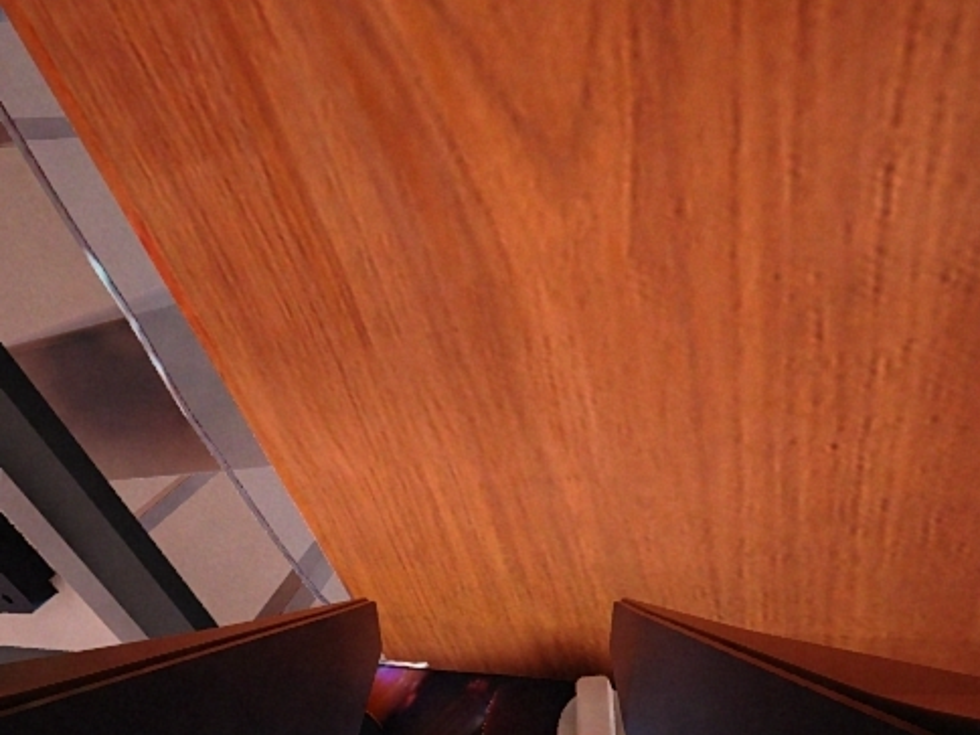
1. Distance the end effector must still advance to draw level with point (193, 608)?
roughly 12.3 cm
2. If I'm looking through this camera, how far away is point (73, 499)?
roughly 21.7 cm
3. The distance from the gripper fingertips to point (94, 468) is what?
roughly 22.4 cm
4. How far sideways must you move the gripper to be aligned with point (73, 499)?
18.9 cm left
5. Relative to the hand, does point (193, 608) fall on the left or right?
left
